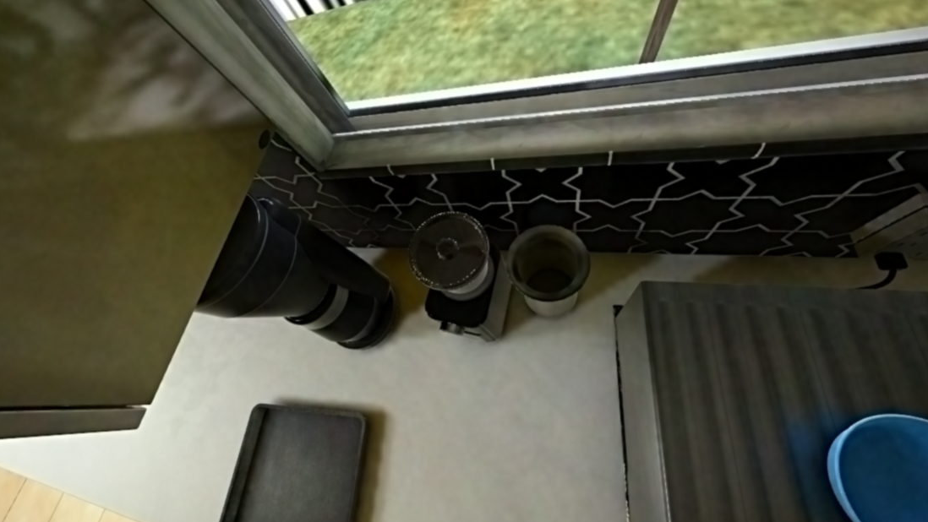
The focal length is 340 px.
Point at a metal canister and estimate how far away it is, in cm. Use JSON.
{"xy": [551, 289], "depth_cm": 68.8}
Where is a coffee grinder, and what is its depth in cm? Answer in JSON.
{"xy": [465, 289], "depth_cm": 51.4}
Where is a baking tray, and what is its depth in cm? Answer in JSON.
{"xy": [318, 471], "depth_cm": 66.2}
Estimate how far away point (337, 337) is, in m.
0.65
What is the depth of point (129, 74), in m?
0.30
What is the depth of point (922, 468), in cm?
28.9
